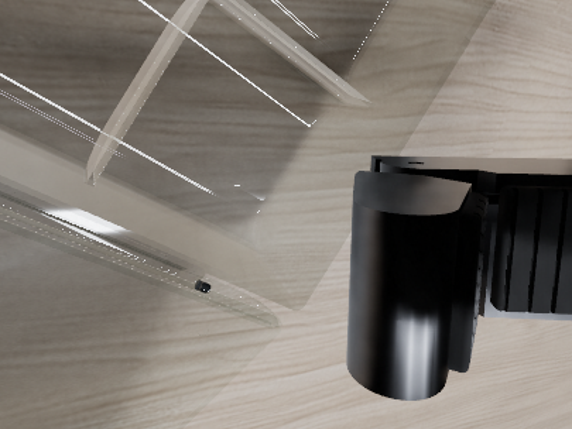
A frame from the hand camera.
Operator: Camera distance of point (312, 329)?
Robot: 19.0 centimeters.
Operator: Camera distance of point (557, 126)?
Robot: 21.1 centimeters.
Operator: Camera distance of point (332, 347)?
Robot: 19.8 centimeters.
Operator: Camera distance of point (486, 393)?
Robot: 26.2 centimeters.
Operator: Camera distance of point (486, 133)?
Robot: 19.2 centimeters.
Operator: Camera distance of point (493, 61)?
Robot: 17.9 centimeters.
